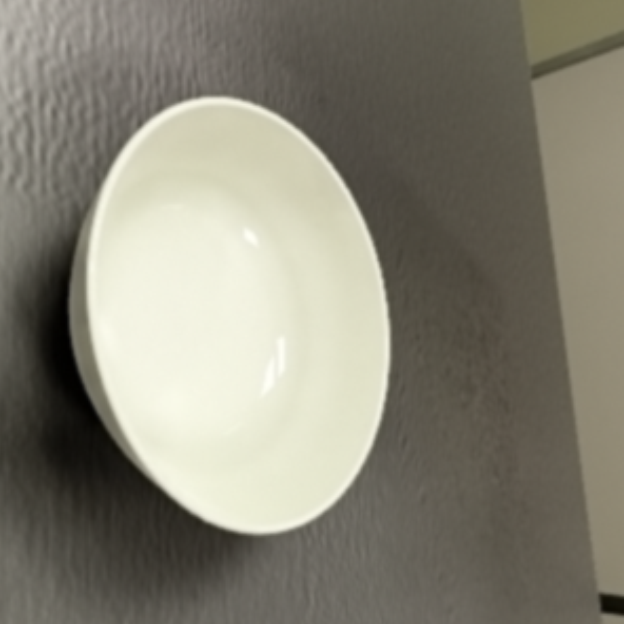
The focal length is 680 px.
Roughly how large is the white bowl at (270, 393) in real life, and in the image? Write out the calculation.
Real span ≈ 13.4 cm
Edge pixels: (229, 99), (229, 528)
Apparent span = 528 - 99 = 429 px
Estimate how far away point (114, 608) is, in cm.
21.9
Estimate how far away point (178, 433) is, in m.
0.233
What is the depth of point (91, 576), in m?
0.215
